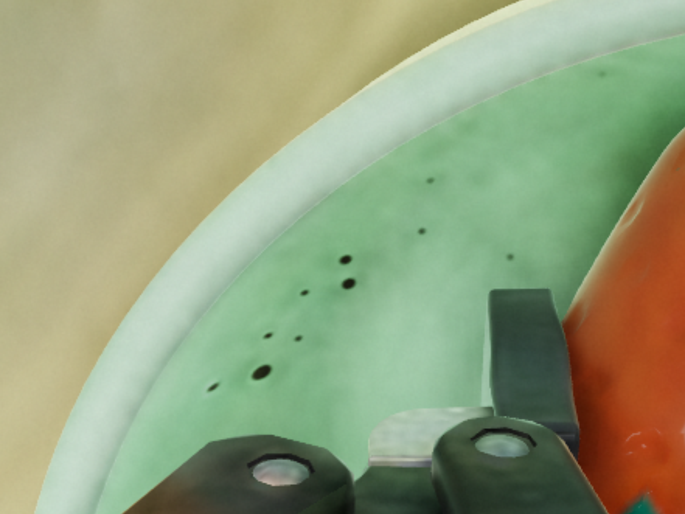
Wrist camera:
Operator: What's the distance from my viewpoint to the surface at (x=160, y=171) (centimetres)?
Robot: 18.5
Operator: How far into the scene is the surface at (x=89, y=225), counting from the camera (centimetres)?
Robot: 18.8
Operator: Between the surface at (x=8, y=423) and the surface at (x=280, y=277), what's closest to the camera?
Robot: surface at (x=280, y=277)
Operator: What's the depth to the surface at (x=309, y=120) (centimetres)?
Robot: 18.1
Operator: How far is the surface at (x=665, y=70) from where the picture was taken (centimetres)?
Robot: 16.8
